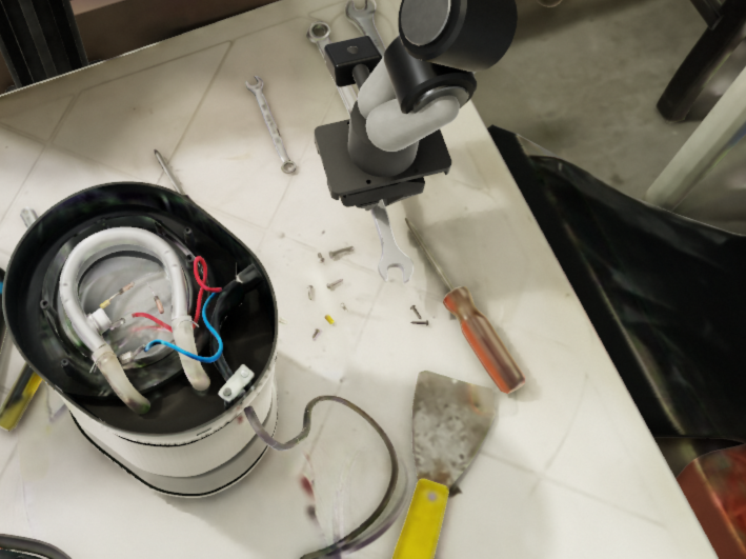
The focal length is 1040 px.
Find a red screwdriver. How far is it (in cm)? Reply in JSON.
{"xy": [511, 376], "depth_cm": 91.2}
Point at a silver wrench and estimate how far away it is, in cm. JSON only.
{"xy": [388, 261], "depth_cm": 92.2}
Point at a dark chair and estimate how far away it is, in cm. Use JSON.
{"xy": [742, 8], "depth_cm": 156.7}
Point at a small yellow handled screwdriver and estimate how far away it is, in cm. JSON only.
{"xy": [2, 419], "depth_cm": 91.3}
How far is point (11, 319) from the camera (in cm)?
72.6
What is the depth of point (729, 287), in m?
1.613
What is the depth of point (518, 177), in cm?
168.8
